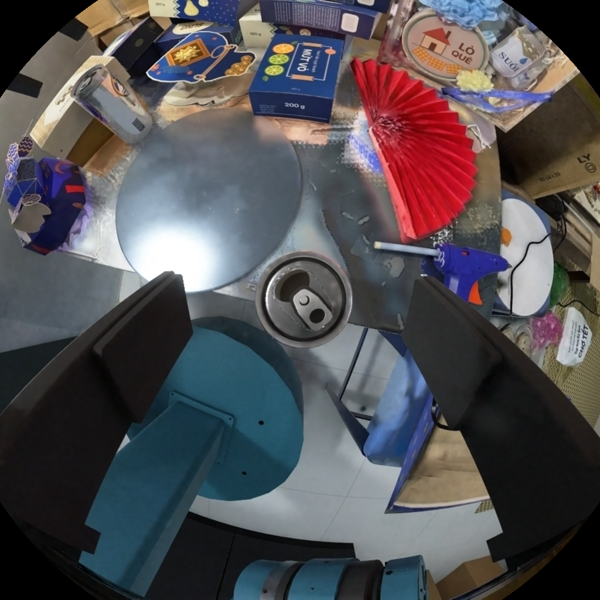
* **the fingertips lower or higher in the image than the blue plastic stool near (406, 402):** Higher
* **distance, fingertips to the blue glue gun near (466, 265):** 23.8cm
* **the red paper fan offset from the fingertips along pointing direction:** 23.3cm
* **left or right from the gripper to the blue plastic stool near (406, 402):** Right
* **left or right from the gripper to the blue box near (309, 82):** Right
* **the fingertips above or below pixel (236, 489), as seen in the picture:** Above
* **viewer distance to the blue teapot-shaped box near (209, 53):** 19.9cm
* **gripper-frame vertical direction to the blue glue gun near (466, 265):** Down
